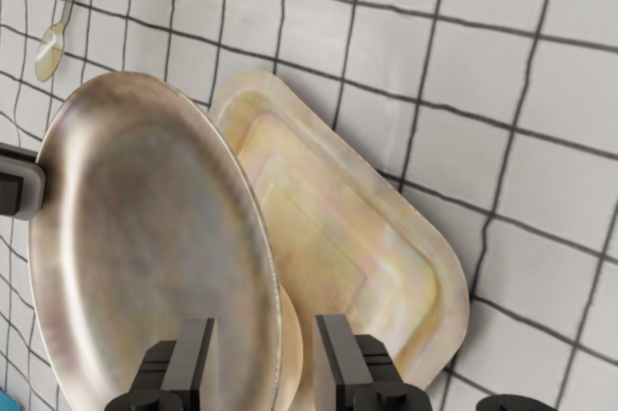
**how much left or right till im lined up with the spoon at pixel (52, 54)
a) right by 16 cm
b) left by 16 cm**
b

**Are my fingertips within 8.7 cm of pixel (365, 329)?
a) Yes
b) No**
b

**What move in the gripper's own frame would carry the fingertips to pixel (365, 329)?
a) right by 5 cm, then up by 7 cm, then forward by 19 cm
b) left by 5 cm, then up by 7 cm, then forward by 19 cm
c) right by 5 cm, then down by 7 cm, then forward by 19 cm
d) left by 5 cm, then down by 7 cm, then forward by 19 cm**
c

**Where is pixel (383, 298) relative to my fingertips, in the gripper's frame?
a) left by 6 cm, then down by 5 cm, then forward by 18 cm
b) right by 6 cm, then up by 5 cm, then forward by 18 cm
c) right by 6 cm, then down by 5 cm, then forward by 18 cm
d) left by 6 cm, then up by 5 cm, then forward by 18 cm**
c

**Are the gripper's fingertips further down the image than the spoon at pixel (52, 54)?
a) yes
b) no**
a

